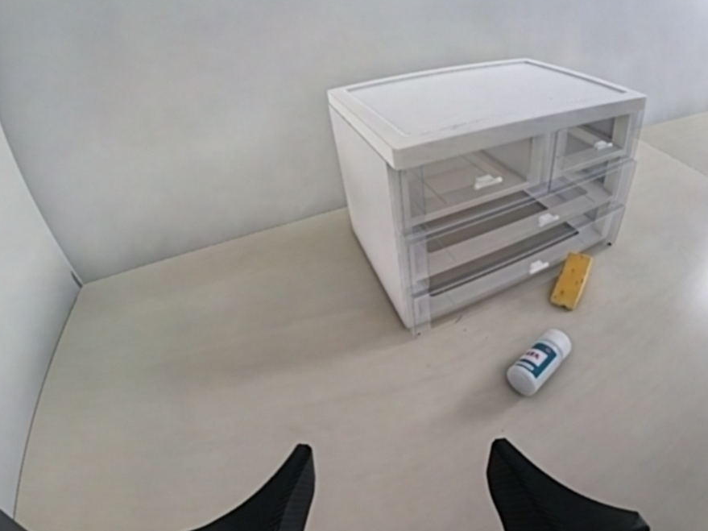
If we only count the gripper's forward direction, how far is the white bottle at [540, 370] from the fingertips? About 18.2 cm.
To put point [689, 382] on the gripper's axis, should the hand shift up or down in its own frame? Down.
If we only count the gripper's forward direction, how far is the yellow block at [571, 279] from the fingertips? About 28.5 cm.
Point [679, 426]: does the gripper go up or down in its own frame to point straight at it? Down.
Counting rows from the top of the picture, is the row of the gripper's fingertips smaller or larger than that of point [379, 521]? Smaller.
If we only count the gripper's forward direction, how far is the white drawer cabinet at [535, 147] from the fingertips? About 22.4 cm.
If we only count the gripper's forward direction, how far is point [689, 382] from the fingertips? About 14.0 cm.
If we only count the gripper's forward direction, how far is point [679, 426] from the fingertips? About 10.4 cm.
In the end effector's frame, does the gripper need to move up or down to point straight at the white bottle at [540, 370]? Down.
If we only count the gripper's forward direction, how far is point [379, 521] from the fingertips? About 10.1 cm.
